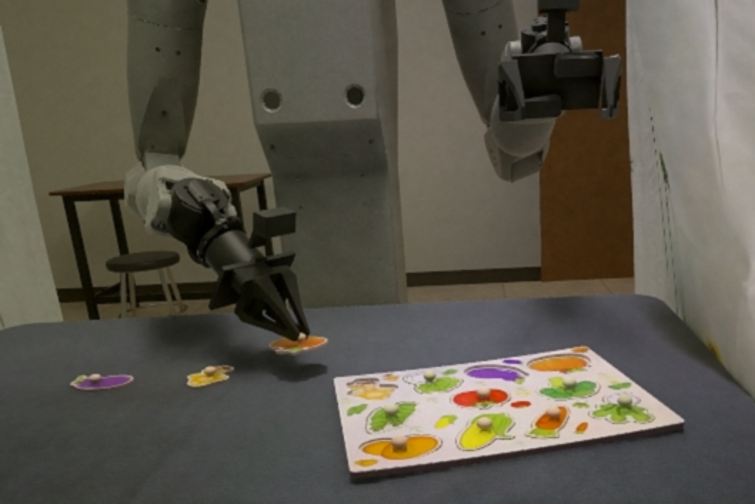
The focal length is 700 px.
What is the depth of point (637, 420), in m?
0.63
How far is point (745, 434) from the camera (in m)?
0.61
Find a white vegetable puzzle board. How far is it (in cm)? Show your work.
Location: (517, 383)
Opposite edges: (342, 428), (644, 390)
Apparent span = sqrt((644 - 342)^2 + (428 - 390)^2) = 304 px
Real span: about 29.6 cm
Depth = focal length * real span / apparent span = 700 * 29.6 / 304 = 68.2 cm
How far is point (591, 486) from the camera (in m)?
0.54
